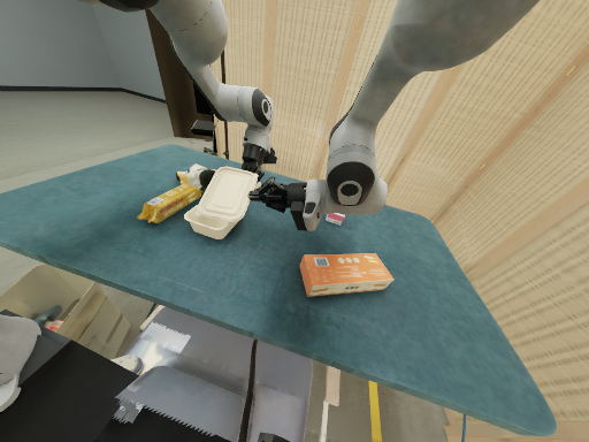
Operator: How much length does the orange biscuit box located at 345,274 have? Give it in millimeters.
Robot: 231mm
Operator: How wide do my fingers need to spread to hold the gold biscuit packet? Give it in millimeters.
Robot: 67mm
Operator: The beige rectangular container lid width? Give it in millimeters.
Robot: 130mm
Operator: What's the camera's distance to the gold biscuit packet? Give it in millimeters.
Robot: 550mm
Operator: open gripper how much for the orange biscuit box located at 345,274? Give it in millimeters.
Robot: 98mm
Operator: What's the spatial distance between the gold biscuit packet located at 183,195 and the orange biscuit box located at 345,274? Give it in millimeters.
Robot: 540mm
